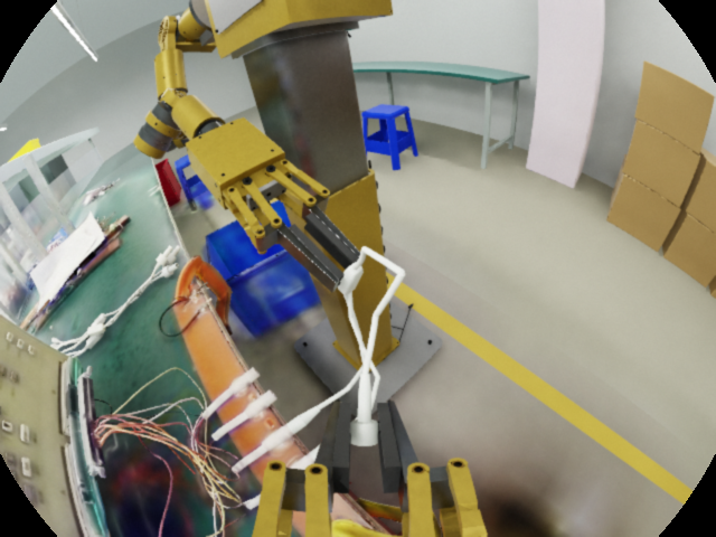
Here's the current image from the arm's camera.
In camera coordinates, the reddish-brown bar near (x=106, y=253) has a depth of 52.9cm.
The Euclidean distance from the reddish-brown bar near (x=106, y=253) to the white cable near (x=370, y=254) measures 76.6cm.
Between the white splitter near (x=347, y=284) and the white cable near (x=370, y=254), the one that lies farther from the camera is the white splitter.
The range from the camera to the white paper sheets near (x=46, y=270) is 46.3cm.
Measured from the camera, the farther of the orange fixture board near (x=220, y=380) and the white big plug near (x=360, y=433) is the orange fixture board.
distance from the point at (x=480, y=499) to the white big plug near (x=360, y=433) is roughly 88.7cm
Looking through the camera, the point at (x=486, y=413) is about 82.7cm away.
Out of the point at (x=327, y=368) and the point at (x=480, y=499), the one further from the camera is the point at (x=327, y=368).
